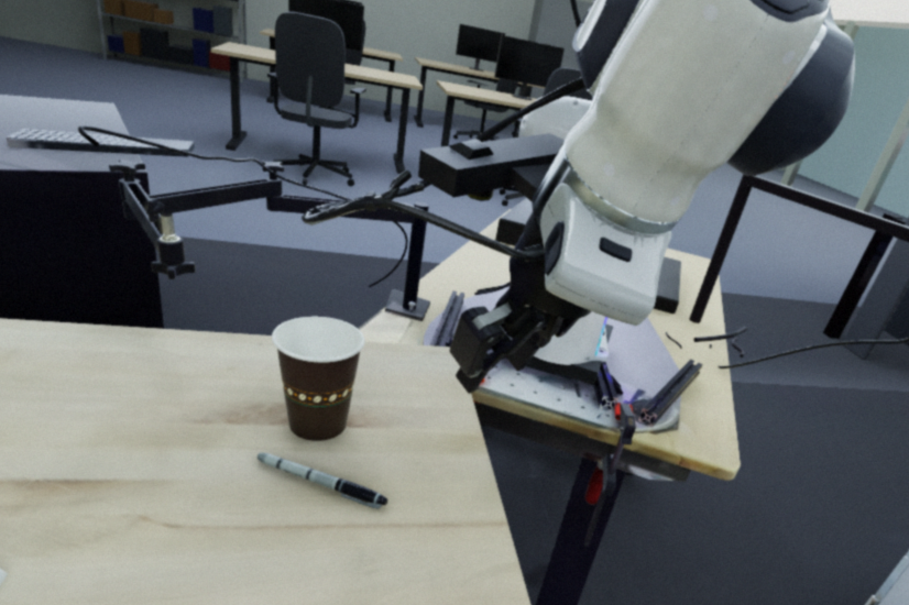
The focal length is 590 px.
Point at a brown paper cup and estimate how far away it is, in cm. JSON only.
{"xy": [307, 362], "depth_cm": 55.2}
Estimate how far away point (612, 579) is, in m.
1.67
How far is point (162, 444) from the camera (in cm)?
56.6
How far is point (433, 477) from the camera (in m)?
0.60
